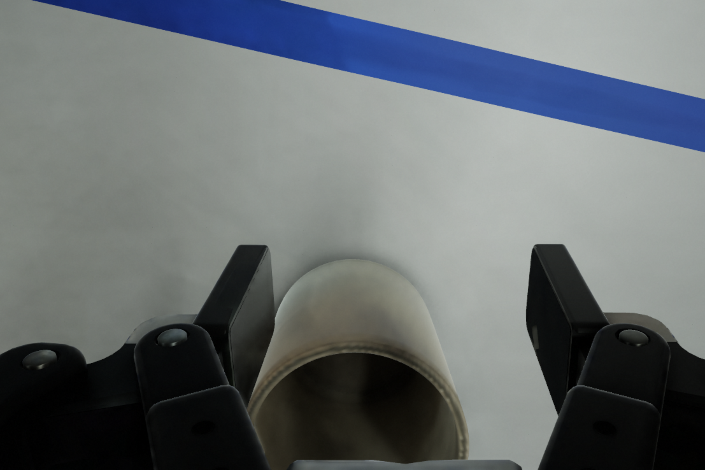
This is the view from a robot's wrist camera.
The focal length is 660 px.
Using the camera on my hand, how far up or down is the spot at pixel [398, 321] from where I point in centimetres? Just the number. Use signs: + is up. -5.6
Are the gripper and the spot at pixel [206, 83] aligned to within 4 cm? no
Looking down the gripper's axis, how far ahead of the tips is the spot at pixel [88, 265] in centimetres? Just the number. 14.1
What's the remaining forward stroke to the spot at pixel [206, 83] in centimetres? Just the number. 15.5
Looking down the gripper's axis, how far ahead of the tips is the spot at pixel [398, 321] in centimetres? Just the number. 7.4
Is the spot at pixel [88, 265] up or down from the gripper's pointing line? down
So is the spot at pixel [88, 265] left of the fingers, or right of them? left
